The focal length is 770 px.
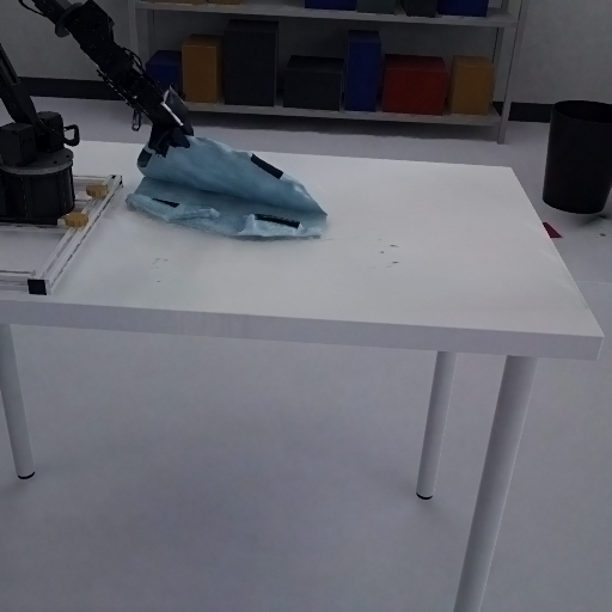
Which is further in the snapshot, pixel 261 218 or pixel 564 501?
pixel 564 501

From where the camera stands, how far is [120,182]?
1.191 meters

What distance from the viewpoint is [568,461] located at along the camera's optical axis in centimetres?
179.4

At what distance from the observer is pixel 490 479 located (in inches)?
41.93

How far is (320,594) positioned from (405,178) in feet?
2.549

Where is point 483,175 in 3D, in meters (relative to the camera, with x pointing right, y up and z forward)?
(0.303, 0.223, 1.319)

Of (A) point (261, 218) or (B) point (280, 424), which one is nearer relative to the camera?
(A) point (261, 218)

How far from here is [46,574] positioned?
1450mm

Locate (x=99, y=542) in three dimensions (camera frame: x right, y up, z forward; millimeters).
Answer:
(-407, -465, 1524)

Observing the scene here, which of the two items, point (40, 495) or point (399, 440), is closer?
point (40, 495)

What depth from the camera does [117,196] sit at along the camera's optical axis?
3.823 ft

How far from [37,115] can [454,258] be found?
589 millimetres

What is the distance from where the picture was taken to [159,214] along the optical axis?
1097mm

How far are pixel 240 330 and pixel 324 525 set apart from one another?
821mm

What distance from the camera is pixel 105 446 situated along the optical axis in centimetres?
176.8

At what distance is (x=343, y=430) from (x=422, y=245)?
882 millimetres

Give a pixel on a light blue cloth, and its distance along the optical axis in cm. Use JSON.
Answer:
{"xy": [228, 188], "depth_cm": 114.2}

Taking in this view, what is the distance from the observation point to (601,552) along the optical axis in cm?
155.8
